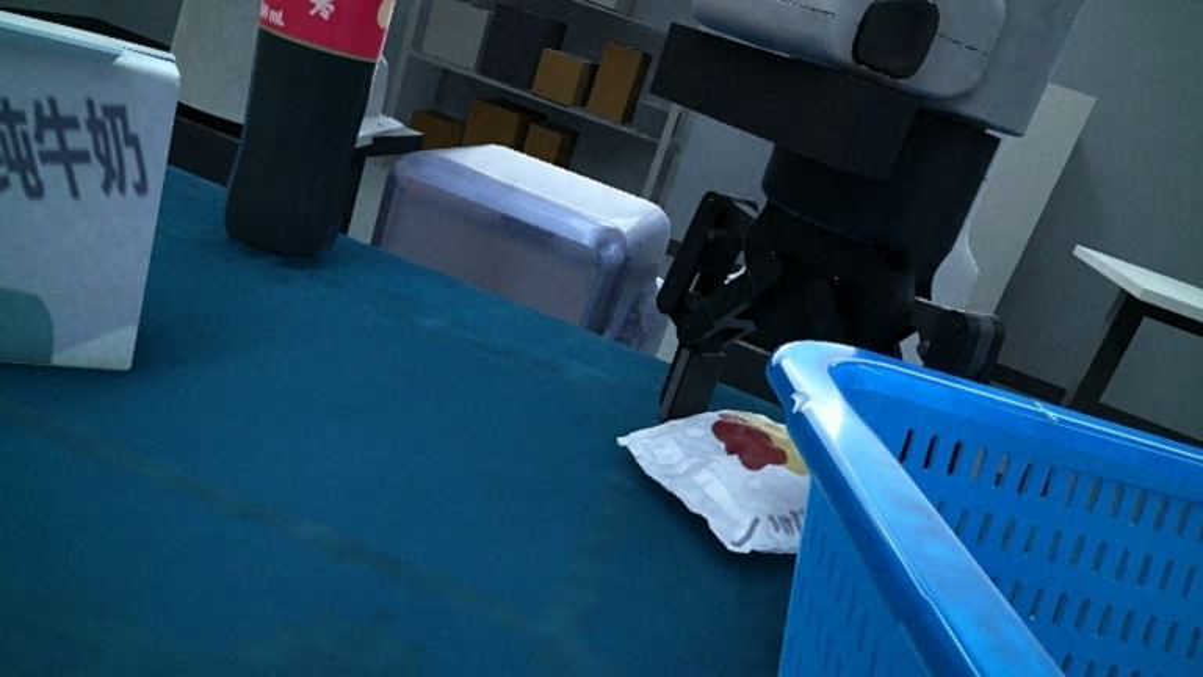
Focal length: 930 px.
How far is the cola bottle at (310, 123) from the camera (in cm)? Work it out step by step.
True size ≈ 5.5 cm
Edge pixels: (246, 111), (358, 133)
Size in pixels = √((358 − 246)² + (133 − 111)²) = 114 px
Distance = focal length × true size / size in pixels = 930 × 5.5 / 114 = 44.9 cm
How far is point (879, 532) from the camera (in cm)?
15.2
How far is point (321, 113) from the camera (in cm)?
46.2
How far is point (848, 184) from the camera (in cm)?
31.5
